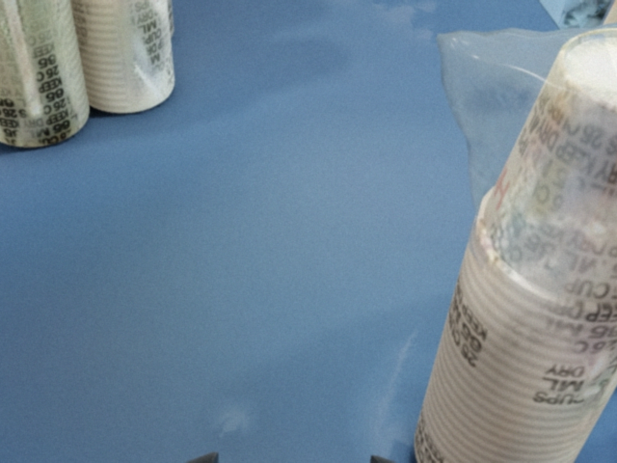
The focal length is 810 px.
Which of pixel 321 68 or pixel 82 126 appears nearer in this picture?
pixel 82 126

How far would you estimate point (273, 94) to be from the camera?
46.6 cm

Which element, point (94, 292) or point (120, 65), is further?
point (120, 65)

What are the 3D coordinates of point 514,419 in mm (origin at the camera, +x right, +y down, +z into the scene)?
(62, 56, 242)

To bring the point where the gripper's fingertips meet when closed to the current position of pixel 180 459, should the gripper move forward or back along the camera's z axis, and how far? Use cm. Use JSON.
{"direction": "forward", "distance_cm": 6.9}

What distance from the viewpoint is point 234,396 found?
0.319 m

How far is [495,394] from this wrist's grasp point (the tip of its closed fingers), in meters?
0.063

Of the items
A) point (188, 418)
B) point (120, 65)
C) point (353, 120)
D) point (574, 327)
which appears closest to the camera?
point (574, 327)

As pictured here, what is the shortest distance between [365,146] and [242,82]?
89 mm

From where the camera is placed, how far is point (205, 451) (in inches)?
11.88

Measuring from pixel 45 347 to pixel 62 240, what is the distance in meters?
0.062

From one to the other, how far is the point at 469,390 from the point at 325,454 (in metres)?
0.080

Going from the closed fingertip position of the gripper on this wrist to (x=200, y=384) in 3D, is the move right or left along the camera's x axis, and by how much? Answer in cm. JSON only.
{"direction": "left", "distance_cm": 3.9}

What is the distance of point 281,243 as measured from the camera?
381 mm

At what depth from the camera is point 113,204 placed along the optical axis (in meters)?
0.394

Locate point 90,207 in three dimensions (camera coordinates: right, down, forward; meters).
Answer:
(-0.106, -0.011, 0.391)

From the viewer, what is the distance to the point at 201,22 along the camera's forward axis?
0.518 metres

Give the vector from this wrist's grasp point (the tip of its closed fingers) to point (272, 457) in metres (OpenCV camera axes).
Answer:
(-0.010, 0.018, 0.072)

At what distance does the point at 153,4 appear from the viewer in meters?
0.412

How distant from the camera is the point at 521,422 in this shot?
242 mm

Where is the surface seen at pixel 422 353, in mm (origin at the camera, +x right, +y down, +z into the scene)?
(48, 51, 339)

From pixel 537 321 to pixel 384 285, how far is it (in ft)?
0.509

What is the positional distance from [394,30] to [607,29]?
1.093ft

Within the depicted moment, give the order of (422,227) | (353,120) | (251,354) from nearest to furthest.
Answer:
(251,354), (422,227), (353,120)

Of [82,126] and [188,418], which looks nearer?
[188,418]

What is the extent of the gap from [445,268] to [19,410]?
0.193 m

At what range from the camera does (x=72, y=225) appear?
15.06 inches
